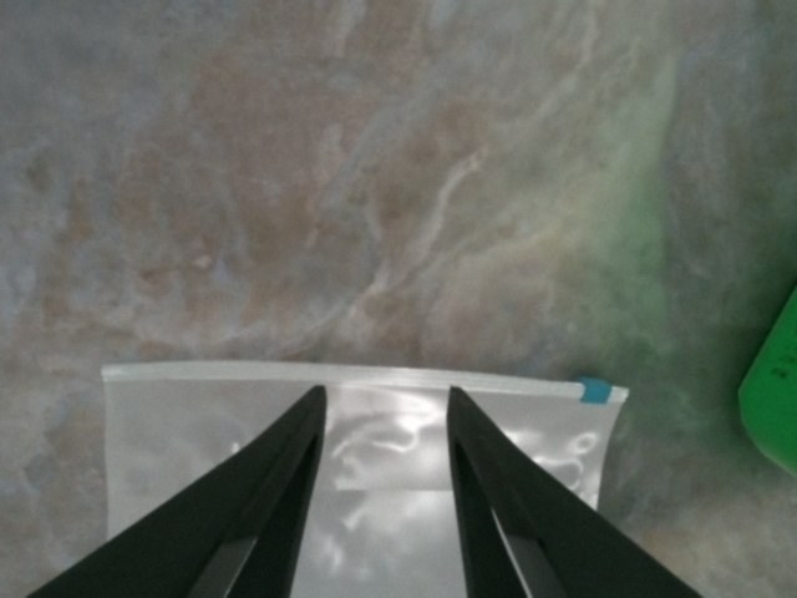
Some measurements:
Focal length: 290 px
- Could you estimate how far the surface at <130, 180> is from the fingertips of the gripper?
A: 59.6 cm
B: 15.6 cm
C: 30.5 cm
- B: 15.6 cm
- Is the surface at <59, 477> rightward of where the gripper currently is?
A: No
B: Yes
- A: No
- How far left or right should I steer the arm to line up with the surface at <293, 14>?
A: left: 4.4 cm
B: right: 4.4 cm
- A: left: 4.4 cm
- For the surface at <59, 477>, give the up-or-down offset from the gripper's boresight in the wrist image.
A: down: 7.7 cm
B: up: 7.7 cm
- A: down: 7.7 cm
- how far do I still have to push forward to be even with the surface at <293, 14>
A: 10.2 cm
B: 5.1 cm
- A: 10.2 cm
- Approach-axis distance from fingertips to the surface at <59, 477>, please.
A: 2.5 cm
B: 4.3 cm
- A: 2.5 cm
